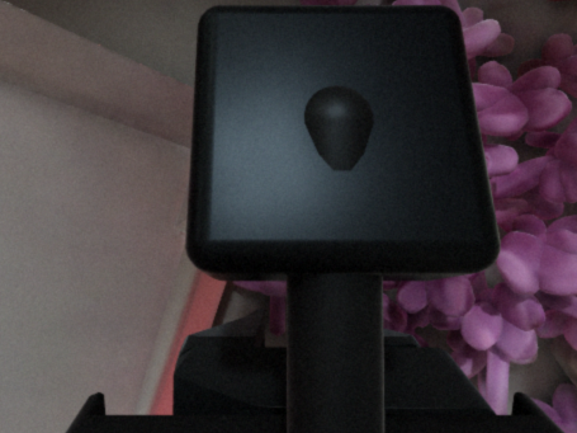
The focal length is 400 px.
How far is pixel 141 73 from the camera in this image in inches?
5.11

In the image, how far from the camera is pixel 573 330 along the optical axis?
0.595 ft

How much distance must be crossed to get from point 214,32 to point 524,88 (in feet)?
0.446

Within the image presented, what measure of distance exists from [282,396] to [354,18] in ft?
0.262

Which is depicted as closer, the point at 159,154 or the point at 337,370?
the point at 337,370

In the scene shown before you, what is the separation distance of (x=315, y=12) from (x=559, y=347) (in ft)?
0.688

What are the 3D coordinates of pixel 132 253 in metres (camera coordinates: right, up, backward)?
(-0.067, -0.015, -0.167)

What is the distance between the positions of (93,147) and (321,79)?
4.70 inches

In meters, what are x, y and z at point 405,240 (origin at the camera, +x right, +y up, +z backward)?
(0.014, -0.003, -0.052)

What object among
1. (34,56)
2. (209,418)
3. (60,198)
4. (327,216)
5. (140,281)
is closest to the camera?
(327,216)

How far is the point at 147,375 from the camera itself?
189mm

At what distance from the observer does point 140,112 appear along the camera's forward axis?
0.145 meters

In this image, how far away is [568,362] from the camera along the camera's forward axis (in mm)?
199

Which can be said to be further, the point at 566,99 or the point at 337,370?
the point at 566,99

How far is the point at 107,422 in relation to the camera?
3.17 inches

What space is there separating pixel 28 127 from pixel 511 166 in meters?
0.165

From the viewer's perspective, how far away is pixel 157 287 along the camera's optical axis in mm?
179

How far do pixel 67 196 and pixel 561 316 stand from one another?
212mm

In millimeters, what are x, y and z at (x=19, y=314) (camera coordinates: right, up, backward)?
(-102, -37, -148)

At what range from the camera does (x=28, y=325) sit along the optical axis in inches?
5.97

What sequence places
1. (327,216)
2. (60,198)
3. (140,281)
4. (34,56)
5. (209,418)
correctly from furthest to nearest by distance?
(140,281), (60,198), (34,56), (209,418), (327,216)

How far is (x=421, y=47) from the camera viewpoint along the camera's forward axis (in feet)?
0.190

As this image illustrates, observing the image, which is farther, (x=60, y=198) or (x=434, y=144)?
(x=60, y=198)
